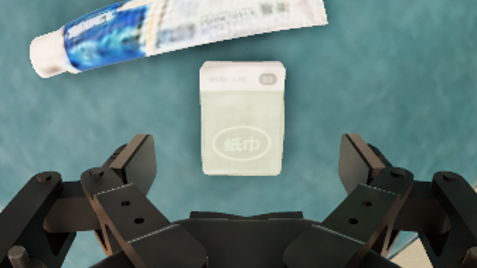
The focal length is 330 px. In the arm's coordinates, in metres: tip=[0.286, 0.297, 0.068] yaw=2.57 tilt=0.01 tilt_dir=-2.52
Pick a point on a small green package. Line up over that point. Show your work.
Small green package: at (230, 98)
Where the gripper would land: (247, 113)
Error right in the picture ≈ -0.011 m
Error up in the picture ≈ 0.010 m
Picture right, in the arm's axes = (cos(yaw), sin(yaw)) = (cos(2.57), sin(2.57)) = (-0.841, 0.541)
Picture up, in the arm's axes = (-sin(yaw), cos(yaw)) = (-0.541, -0.841)
Move = error right × picture right + error up × picture up = -0.011 × (-0.841, 0.541) + 0.010 × (-0.541, -0.841) = (0.004, -0.014) m
Target = tip + move = (0.286, 0.297) + (0.004, -0.014) = (0.290, 0.283) m
Distance to move = √(0.004² + (-0.014)²) = 0.015 m
Lined up before the move (within 0.02 m)? 0.015 < 0.02, so yes
